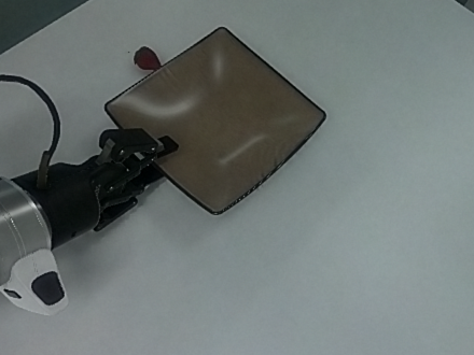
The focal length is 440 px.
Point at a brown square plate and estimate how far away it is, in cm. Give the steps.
Position in the image: (207, 87)
Edge pixels: (164, 64), (273, 173)
Apparent size = sqrt((273 - 164)**2 + (173 - 64)**2) = 154 px
Real size ~ 21.3 cm
Distance from the camera = focal length * real size / apparent size = 440 * 21.3 / 154 = 60.9 cm
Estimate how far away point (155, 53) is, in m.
0.667
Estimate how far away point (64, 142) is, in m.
0.588
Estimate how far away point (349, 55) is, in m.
0.721
